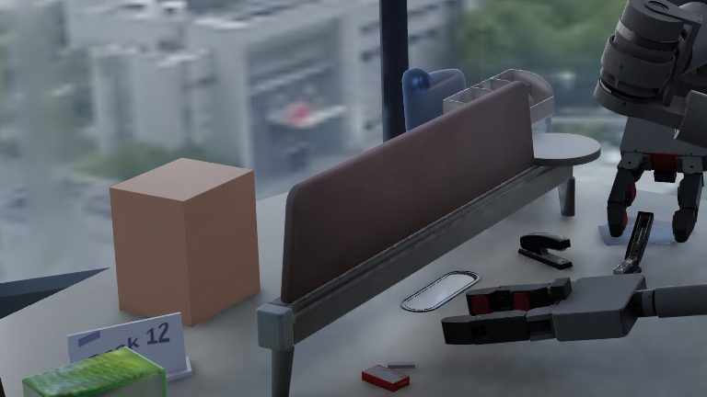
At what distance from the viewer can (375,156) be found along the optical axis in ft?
8.909

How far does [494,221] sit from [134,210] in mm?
672

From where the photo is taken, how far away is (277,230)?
3.342 m

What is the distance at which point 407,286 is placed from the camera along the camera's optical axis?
9.926 feet

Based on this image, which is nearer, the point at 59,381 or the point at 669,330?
the point at 59,381

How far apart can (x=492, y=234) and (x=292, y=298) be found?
0.798m

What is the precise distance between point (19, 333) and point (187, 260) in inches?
12.68

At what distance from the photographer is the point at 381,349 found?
9.040 feet

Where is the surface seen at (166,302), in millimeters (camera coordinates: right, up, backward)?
(-325, -181, -2889)

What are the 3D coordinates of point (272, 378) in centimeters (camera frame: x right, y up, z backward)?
(-12.6, -27.9, -258.1)

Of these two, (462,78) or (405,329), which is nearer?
(405,329)

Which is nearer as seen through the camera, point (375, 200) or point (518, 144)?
point (375, 200)

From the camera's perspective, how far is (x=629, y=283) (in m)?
2.623

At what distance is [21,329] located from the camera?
9.479 feet

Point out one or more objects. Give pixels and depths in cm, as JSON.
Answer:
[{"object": "staple box", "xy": [393, 379], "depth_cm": 260.4}, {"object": "dark stapler", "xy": [638, 231], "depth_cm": 309.3}, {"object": "carton", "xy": [190, 258], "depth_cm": 283.8}]

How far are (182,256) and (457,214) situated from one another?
0.500 metres

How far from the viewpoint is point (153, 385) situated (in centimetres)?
216.7

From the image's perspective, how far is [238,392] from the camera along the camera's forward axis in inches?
102.85
